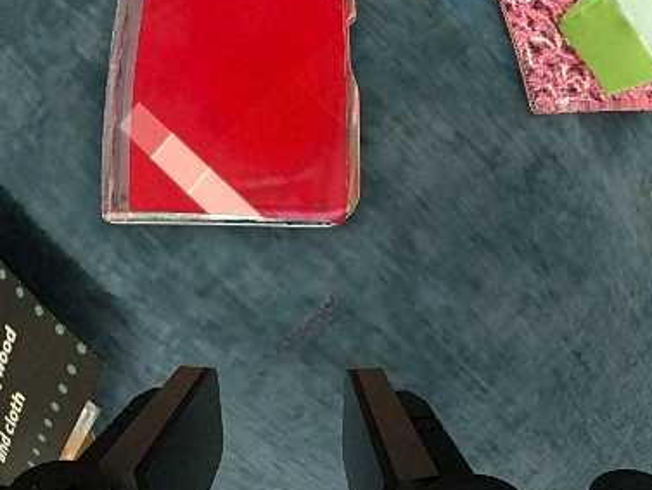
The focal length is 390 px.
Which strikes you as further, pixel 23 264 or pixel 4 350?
pixel 23 264

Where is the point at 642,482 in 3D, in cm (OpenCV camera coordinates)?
(3.5, 2.5, 2.6)

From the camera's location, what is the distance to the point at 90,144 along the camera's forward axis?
12.0 centimetres

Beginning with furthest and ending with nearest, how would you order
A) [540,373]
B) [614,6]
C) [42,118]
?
[540,373], [42,118], [614,6]

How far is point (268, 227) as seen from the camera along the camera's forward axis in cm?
12.6

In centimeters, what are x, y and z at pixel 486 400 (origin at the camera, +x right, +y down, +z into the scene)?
(6.5, 6.1, 13.7)

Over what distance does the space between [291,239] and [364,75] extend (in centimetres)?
6.1

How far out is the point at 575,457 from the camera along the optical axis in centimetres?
14.5

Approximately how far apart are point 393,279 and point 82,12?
0.16 meters

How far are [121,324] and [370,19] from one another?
0.464ft

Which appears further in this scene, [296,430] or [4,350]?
[296,430]

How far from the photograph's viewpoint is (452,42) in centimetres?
12.3

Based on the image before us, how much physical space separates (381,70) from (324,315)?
0.283ft

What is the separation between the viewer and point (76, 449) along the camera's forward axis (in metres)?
0.10

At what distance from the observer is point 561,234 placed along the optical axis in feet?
0.43

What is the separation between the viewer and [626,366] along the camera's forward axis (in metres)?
0.14

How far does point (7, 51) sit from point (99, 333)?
0.423 feet

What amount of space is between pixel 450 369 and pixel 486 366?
0.01 m

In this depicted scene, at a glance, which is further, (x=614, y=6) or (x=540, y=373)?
(x=540, y=373)

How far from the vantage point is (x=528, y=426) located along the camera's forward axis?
0.460 ft

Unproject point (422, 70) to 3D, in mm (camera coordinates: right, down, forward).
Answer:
(34, -61, 124)

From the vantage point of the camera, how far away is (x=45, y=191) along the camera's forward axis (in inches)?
4.72

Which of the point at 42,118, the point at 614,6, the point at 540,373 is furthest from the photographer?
the point at 540,373
